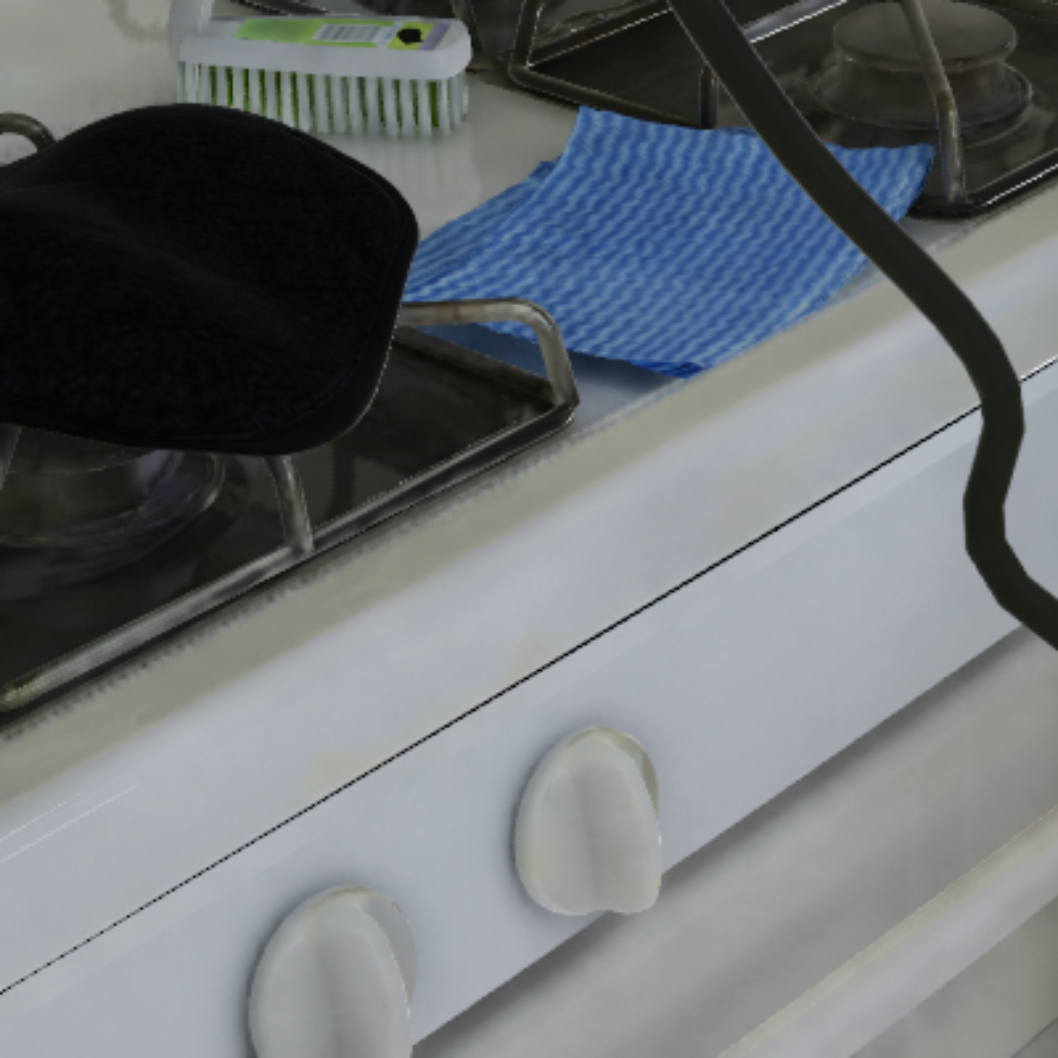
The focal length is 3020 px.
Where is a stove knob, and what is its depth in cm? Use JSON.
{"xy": [599, 839], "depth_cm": 79.4}
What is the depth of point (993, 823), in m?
0.981
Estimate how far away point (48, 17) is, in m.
1.165
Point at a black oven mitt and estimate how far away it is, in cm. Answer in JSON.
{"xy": [128, 308], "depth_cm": 76.8}
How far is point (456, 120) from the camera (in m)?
1.060
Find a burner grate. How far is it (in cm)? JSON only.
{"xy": [321, 535], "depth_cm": 79.6}
